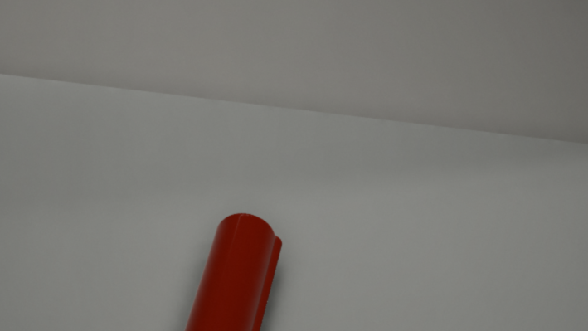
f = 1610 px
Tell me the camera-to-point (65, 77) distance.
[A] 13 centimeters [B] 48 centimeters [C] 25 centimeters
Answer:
[B] 48 centimeters
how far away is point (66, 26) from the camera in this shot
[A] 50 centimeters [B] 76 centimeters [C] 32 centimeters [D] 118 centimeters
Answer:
[A] 50 centimeters
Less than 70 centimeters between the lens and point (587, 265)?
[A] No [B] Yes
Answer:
[B] Yes
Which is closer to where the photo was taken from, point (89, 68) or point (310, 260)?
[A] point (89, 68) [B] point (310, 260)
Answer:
[B] point (310, 260)
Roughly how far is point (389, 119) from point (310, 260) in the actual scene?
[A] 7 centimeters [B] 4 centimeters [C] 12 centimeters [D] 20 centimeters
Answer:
[A] 7 centimeters
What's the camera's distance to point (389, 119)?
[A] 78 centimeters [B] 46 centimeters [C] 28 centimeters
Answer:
[B] 46 centimeters
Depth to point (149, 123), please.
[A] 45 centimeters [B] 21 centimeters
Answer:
[A] 45 centimeters
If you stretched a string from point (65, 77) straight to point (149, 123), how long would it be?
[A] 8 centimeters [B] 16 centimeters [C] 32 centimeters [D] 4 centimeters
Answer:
[D] 4 centimeters
